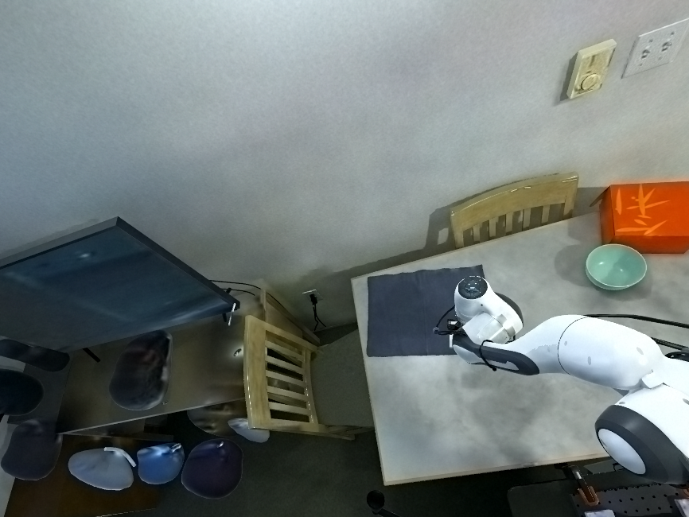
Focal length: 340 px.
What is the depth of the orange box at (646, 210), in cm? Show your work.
True size ≈ 22.3 cm
Edge pixels: (645, 183), (648, 253)
Size in the image = √((648 − 645)² + (253 − 183)²) = 70 px
Depth = focal length × true size / size in the image = 340 × 22.3 / 70 = 108.3 cm
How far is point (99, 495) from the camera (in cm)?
175.4
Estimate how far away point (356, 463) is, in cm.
181.7
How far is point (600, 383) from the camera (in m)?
0.552
